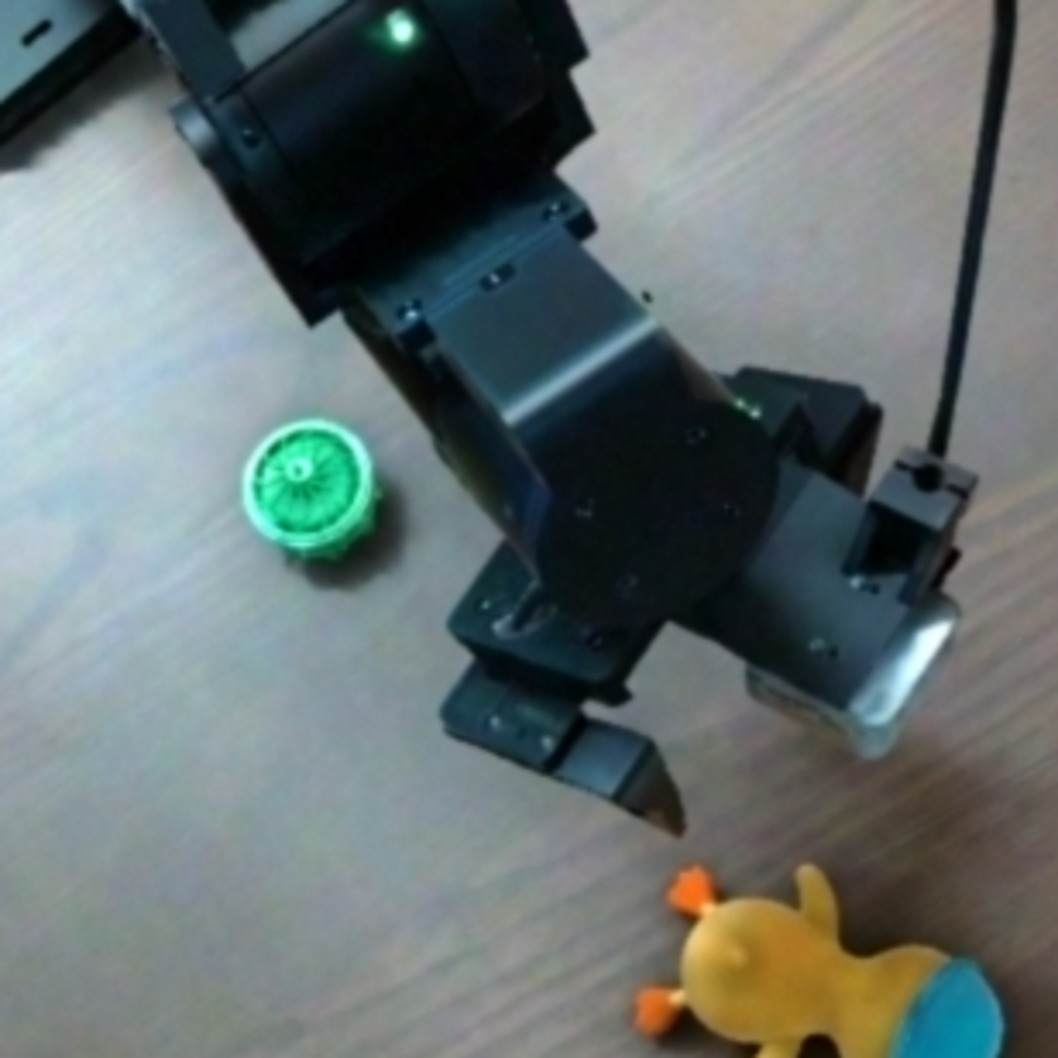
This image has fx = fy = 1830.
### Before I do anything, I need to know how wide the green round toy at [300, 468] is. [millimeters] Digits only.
53

